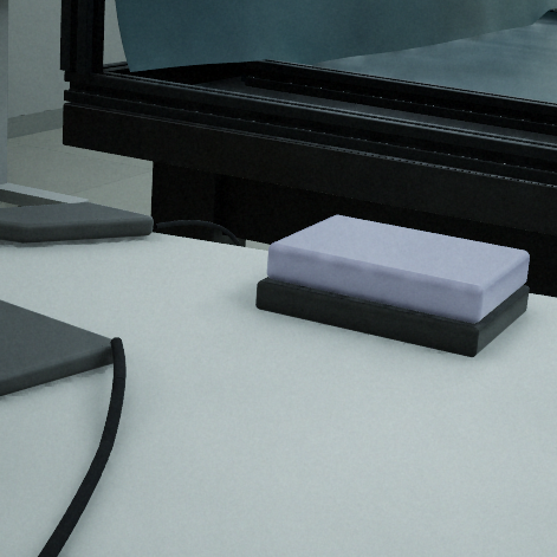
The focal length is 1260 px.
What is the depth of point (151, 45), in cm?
82.5
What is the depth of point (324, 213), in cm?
82.6
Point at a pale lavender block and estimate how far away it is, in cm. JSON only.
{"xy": [305, 265], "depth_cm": 48.8}
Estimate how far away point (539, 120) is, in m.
0.865
